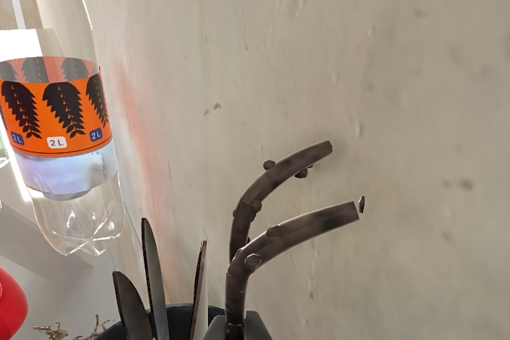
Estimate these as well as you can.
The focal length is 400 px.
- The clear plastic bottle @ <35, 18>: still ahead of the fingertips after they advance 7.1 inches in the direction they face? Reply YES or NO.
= YES
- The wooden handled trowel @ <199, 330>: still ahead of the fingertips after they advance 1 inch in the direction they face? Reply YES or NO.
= NO
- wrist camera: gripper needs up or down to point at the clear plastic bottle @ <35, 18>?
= up
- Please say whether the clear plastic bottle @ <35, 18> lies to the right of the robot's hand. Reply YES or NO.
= NO
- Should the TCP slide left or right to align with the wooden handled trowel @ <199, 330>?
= left
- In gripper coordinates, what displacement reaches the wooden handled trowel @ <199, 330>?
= left by 0.5 inches, down by 0.4 inches and forward by 0.4 inches
